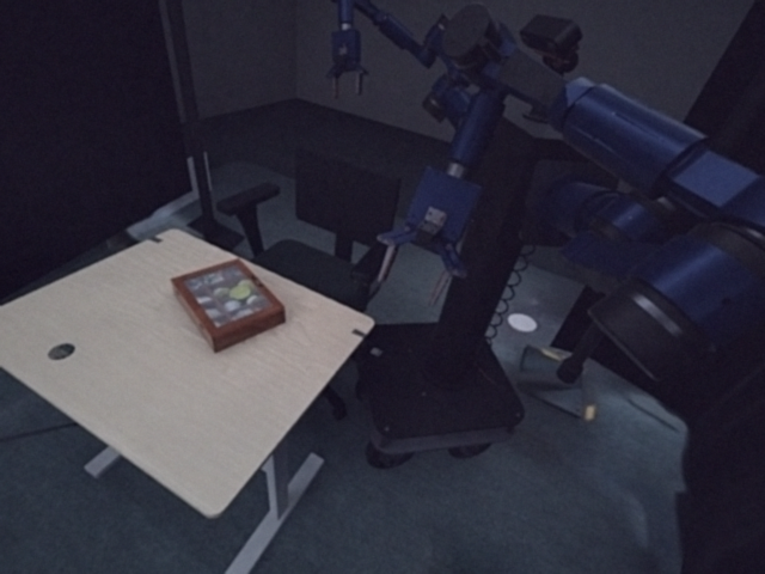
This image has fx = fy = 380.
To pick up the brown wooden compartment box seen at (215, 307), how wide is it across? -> about 20.3 centimeters
